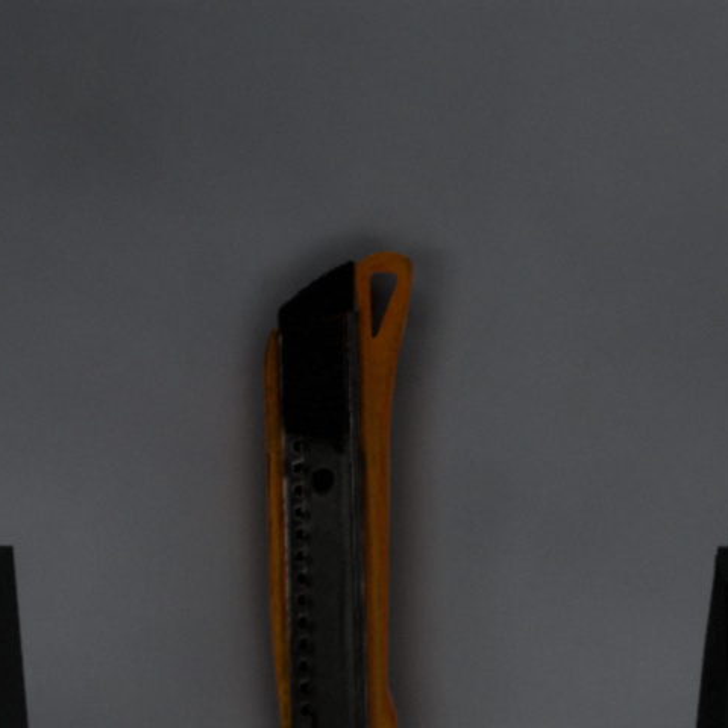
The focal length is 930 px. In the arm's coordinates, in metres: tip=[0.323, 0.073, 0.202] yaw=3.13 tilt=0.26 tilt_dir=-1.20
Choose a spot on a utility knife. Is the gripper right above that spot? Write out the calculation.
Utility knife: at (307, 466)
Where the gripper would land: (394, 466)
Offset right in the image: about -0.021 m
Offset up in the image: about 0.001 m
Image right, in the arm's axes = (cos(yaw), sin(yaw)) = (cos(3.13), sin(3.13)) = (-1.000, 0.012)
Image up, in the arm's axes = (-sin(yaw), cos(yaw)) = (-0.012, -1.000)
Move = offset right * image right + offset up * image up = -0.021 * (-1.000, 0.012) + 0.001 * (-0.012, -1.000) = (0.021, -0.001) m
New position = tip + move = (0.323, 0.073) + (0.021, -0.001) = (0.344, 0.072) m
Length of the move = sqrt(0.021^2 + (-0.001)^2) = 0.021 m
Lined up (within 0.02 m)? 0.021 >= 0.02, so no
